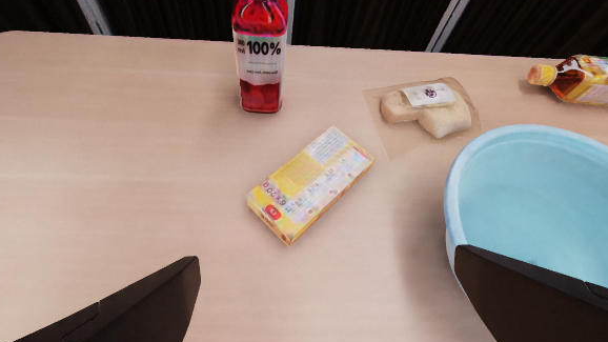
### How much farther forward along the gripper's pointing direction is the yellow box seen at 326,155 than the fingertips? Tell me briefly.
About 0.284 m.

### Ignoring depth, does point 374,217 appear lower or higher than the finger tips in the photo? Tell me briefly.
In the photo, point 374,217 appears higher than the finger tips.

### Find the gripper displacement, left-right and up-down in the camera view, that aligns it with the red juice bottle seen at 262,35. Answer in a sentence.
The offset is 0.044 m to the left and 0.123 m up.

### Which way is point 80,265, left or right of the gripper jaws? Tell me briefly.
My answer: left.

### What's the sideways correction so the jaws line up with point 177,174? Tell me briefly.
0.156 m to the left or so.

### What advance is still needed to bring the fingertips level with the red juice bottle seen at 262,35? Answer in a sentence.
That'd be 0.260 m.

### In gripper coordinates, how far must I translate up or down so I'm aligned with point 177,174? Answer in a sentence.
The up/down offset of point 177,174 from the tool axis, in the end effector's frame, is 0.037 m down.

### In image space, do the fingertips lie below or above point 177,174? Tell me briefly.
The fingertips appear below point 177,174 in the picture.

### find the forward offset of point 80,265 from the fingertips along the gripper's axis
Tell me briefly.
0.202 m more.

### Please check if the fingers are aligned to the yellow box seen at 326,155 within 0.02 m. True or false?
false

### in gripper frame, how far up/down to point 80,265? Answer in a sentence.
The gripper's vertical error to point 80,265, expressed in its own frame, is 0.115 m down.

